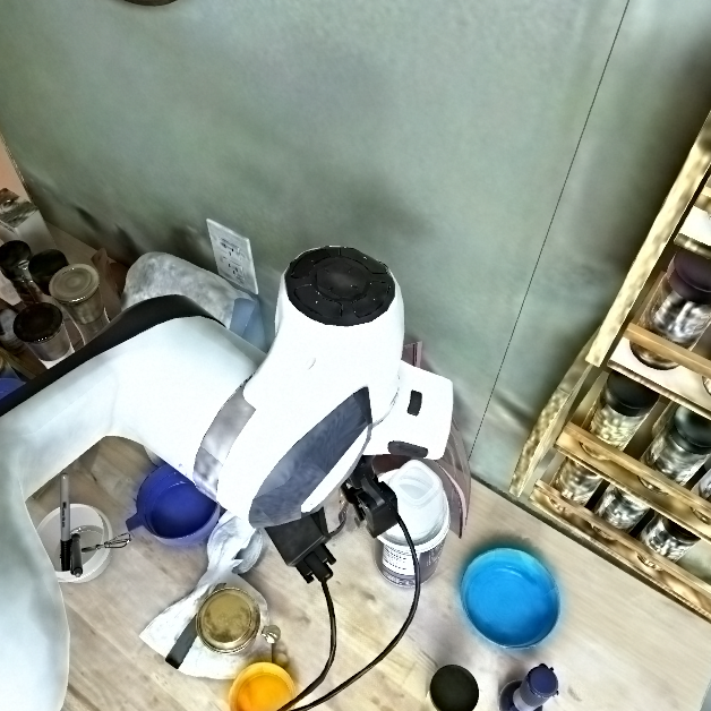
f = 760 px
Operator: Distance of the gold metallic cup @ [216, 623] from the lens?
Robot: Around 864 millimeters.
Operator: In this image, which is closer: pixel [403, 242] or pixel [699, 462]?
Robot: Looks like pixel [699, 462].
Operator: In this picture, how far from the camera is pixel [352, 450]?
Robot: Roughly 483 millimeters from the viewpoint.
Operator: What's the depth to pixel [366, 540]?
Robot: Close to 991 millimeters.
